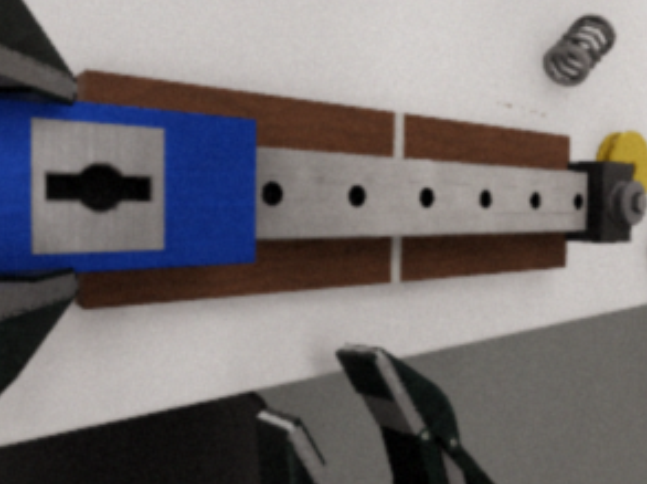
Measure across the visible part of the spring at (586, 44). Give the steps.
Actual size ≈ 4.9 cm
Edges: (552, 79), (609, 22)
Size in pixels = √((609 - 552)² + (79 - 22)²) = 81 px
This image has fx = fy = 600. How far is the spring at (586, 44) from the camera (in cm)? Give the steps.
Depth = focal length · actual size / size in pixels = 600 · 4.9 / 81 = 36.3 cm
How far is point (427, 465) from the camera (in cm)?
23.9
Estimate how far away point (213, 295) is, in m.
0.239
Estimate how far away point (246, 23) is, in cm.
26.1
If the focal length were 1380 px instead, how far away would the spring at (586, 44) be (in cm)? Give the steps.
Depth = focal length · actual size / size in pixels = 1380 · 4.9 / 81 = 83.5 cm
